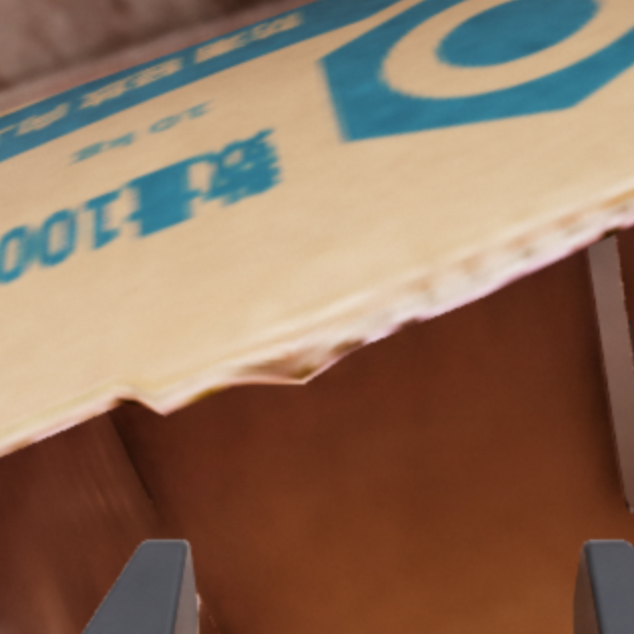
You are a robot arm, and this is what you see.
Depth of the point at (387, 630) from the viewer? Answer in a sentence.
Answer:
By my estimate, the point at (387, 630) is 375 mm from the camera.
What distance is the point at (379, 486) from the camera at? Answer in a sentence.
Answer:
The distance from the camera to the point at (379, 486) comes out to 352 mm.
Can you tell me whether the point at (339, 17) or the point at (331, 437) is closer to the camera? Answer in a sentence.
Answer:
Of the point at (331, 437) and the point at (339, 17), the one nearer the lens is the point at (339, 17).
Is the point at (490, 83) less than 100 mm away from where the picture was taken? True or false?
Answer:
false
